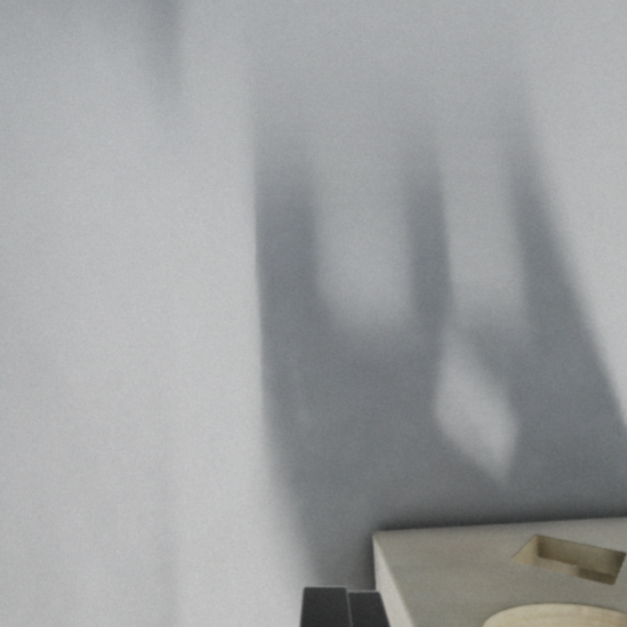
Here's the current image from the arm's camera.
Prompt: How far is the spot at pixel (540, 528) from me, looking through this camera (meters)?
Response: That's 0.224m.

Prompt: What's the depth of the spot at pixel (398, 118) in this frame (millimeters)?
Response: Around 262mm.

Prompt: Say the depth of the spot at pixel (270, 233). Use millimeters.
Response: That's 252mm.

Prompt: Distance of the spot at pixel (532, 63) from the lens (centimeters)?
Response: The depth is 26.8cm.

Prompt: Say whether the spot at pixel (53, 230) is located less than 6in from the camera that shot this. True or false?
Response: False.

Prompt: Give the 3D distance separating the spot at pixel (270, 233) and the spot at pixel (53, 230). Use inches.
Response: roughly 4.3in

